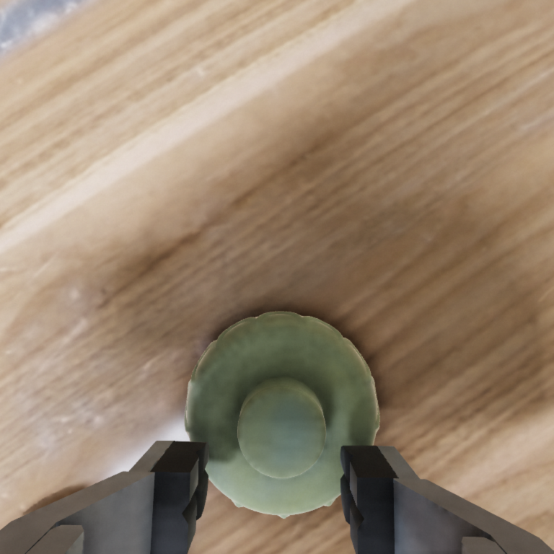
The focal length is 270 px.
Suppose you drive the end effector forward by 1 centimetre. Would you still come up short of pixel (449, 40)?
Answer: yes
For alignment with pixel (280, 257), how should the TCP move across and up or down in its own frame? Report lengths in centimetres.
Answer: right 0.2 centimetres, then up 6.6 centimetres
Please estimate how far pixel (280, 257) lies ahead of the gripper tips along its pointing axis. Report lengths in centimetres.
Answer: roughly 2.2 centimetres
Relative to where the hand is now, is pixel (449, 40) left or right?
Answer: right
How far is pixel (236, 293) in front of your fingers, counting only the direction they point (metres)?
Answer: roughly 0.022 metres
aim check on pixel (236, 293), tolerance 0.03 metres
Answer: no
